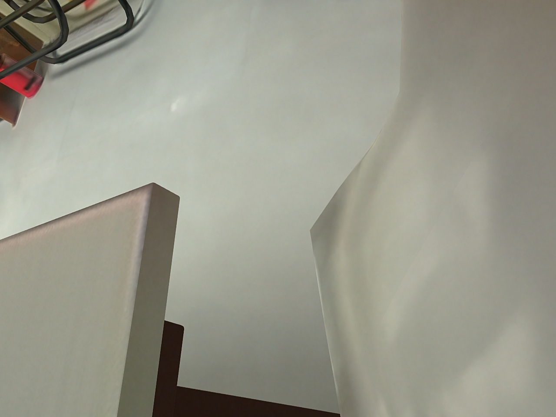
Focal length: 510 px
Question: Which of these is closer to the viewer: the spot at (423,103) or the spot at (476,350)? Answer in JSON.
Answer: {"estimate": "spot at (476,350)"}

Question: Please tell me the depth of the spot at (519,87) as seen from the camera. Report lengths in mm. Answer in JSON.
Answer: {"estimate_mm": 153}

Question: Could you check which is nearer to the camera, the spot at (2,62) or the spot at (406,321)? Answer in JSON.
Answer: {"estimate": "spot at (406,321)"}

Question: What's the distance to the spot at (335,306) from the camera position (mm)? Answer in JSON.
Answer: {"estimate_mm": 244}

Question: the depth at the spot at (532,282) (mm)? Answer in JSON.
Answer: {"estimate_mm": 137}

